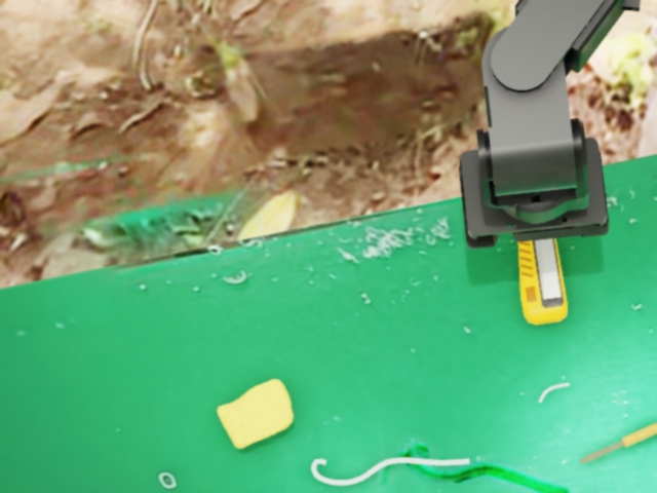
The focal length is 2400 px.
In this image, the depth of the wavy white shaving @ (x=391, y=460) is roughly 6ft.
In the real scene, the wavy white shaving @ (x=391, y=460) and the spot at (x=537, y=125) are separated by 1ft, point to point.
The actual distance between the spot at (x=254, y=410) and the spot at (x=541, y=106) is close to 1ft.
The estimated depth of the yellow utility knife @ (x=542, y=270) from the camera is 6ft.
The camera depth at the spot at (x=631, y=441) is 6ft.
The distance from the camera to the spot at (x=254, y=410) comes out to 6ft.
